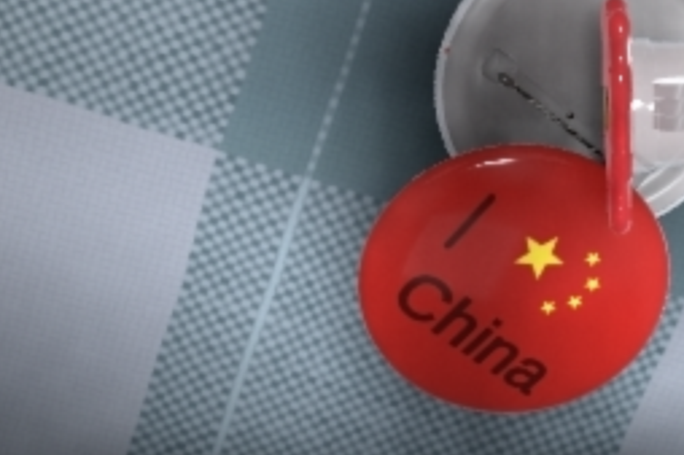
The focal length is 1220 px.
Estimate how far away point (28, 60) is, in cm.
17.0
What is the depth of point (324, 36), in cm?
17.0
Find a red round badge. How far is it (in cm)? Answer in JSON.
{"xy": [515, 259], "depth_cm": 17.1}
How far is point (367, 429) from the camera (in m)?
0.192
